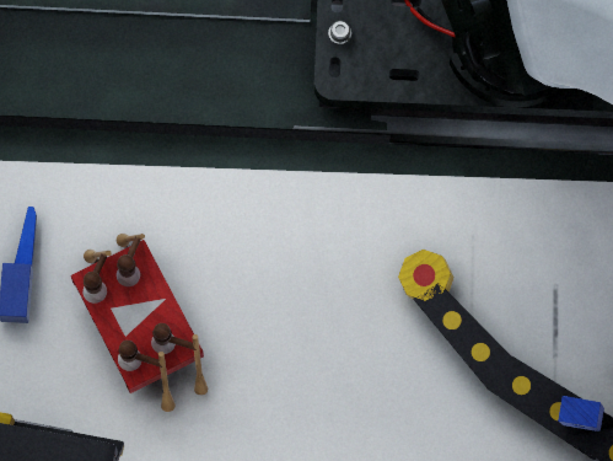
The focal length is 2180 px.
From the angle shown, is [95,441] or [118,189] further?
[118,189]

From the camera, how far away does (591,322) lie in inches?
42.50

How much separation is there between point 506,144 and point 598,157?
0.049 metres

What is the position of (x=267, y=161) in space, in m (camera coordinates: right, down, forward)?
(-0.020, -0.035, 1.113)

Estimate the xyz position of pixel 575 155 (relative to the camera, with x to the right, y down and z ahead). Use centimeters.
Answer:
(13.8, -3.9, 111.8)

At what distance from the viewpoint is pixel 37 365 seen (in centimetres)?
106.7

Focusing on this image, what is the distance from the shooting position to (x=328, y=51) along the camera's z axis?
1097mm

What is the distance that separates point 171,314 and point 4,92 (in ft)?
0.498

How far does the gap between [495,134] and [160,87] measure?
172 mm

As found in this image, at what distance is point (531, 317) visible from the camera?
3.542ft

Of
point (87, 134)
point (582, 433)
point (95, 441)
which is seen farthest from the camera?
point (87, 134)

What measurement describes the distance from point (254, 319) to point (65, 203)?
112 mm

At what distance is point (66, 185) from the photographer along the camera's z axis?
1.095m

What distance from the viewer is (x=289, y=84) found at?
111.2cm

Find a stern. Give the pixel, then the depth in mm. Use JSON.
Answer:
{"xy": [544, 401], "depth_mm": 1046}

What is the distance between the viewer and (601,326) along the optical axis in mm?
1079

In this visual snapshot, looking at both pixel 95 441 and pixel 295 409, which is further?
pixel 295 409

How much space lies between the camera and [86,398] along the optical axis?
106.2 centimetres

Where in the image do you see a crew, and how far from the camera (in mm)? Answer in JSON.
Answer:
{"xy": [150, 339], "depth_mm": 1047}
